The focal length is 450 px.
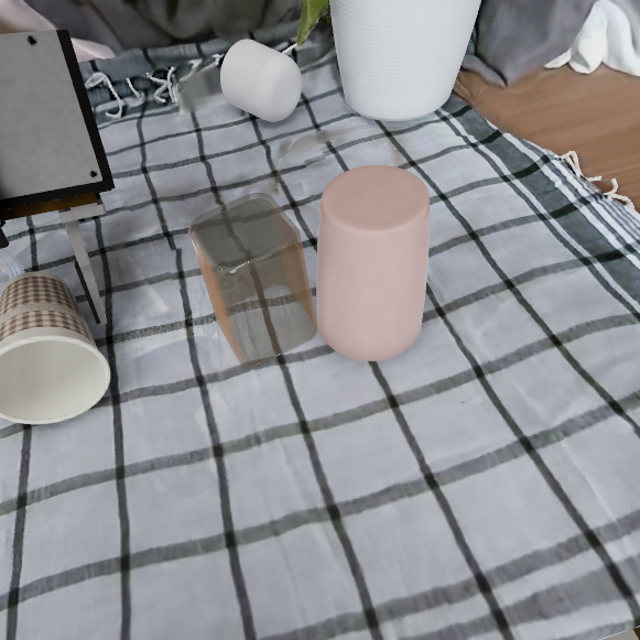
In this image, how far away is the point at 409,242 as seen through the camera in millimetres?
243

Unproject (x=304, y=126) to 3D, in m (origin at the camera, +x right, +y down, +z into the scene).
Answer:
(-0.018, -0.208, 0.500)

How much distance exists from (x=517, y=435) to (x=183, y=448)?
205 millimetres

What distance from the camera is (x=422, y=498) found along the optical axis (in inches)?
10.01

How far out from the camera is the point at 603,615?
0.711 feet

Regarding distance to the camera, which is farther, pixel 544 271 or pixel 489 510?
pixel 544 271

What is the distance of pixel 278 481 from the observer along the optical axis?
264mm

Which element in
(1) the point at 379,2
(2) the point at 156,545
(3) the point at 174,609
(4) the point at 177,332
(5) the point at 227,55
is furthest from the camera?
(5) the point at 227,55

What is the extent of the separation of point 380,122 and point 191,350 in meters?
0.33

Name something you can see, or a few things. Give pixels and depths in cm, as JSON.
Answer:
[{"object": "brown checked paper cup", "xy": [45, 357], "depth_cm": 32.5}, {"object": "pink cup", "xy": [383, 240], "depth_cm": 23.6}, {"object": "clear square cup", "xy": [227, 242], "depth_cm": 25.8}, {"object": "small white cup", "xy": [270, 84], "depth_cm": 46.2}]

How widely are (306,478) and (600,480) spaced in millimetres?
162

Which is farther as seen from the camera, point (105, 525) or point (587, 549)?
point (105, 525)

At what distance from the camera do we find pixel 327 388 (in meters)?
0.30

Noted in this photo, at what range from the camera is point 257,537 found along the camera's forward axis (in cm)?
24.5

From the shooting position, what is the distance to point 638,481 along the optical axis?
252mm

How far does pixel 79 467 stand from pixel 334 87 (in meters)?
0.48

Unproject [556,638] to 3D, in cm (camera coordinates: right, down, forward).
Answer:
(11.1, 15.1, 21.2)

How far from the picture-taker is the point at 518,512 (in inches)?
9.80
